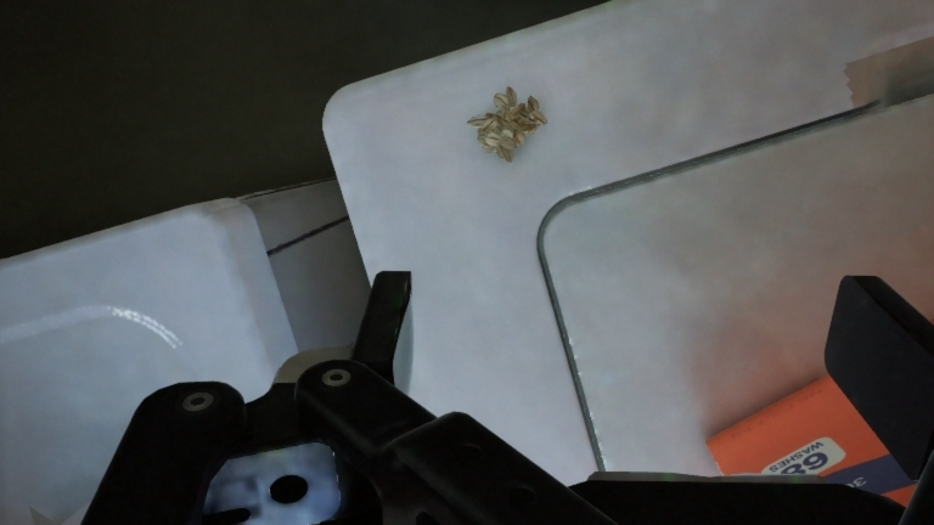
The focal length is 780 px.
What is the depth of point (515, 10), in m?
1.245
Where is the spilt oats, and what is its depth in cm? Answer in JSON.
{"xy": [512, 128], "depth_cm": 37.7}
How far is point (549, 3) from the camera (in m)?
1.240
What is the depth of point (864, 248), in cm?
37.1
